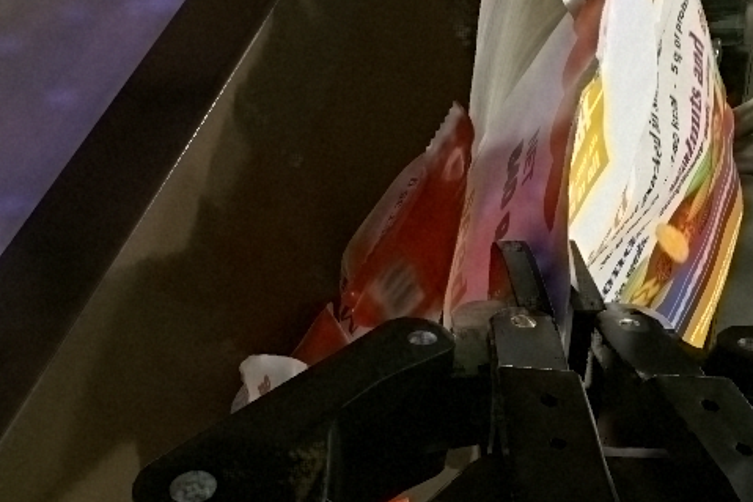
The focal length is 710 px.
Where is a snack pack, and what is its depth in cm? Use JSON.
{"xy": [373, 288], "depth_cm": 20.1}
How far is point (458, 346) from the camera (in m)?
0.128
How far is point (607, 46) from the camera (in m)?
0.155
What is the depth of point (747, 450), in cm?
8.9
